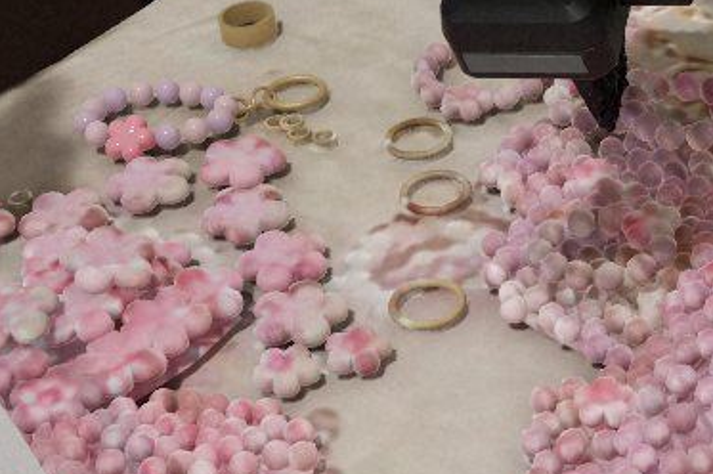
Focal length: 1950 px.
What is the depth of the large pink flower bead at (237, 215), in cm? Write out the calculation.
True size ≈ 2.8 cm
Endpoints: (200, 220), (290, 210)
Size in pixels = √((290 - 200)² + (220 - 210)²) = 91 px
Depth = focal length × true size / size in pixels = 1950 × 2.8 / 91 = 60.0 cm
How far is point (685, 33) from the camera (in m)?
0.67
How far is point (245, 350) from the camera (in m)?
0.56
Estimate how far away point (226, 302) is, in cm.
56.0
